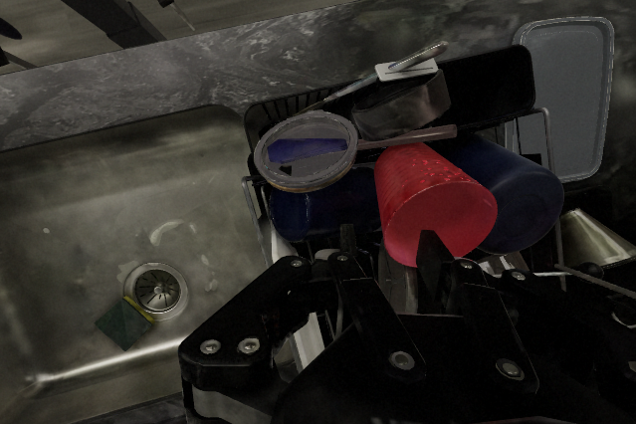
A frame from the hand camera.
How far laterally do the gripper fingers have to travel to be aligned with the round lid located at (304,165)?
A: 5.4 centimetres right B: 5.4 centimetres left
B
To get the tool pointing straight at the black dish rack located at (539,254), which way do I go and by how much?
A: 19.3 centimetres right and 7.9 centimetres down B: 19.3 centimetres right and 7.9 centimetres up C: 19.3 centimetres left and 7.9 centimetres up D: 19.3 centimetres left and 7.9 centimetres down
A
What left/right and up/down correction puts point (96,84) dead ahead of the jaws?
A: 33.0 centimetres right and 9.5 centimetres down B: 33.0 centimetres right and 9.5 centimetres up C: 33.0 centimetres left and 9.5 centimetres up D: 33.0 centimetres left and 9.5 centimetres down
C
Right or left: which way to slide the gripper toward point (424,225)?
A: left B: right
B
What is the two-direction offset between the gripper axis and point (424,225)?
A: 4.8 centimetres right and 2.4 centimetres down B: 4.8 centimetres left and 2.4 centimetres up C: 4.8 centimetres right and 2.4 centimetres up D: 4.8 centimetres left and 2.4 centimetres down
A
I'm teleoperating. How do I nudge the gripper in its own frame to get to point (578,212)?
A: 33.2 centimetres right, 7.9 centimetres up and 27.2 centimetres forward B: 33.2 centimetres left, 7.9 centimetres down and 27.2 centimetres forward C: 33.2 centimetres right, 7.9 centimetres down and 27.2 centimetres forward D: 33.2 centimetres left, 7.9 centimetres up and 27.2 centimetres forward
C
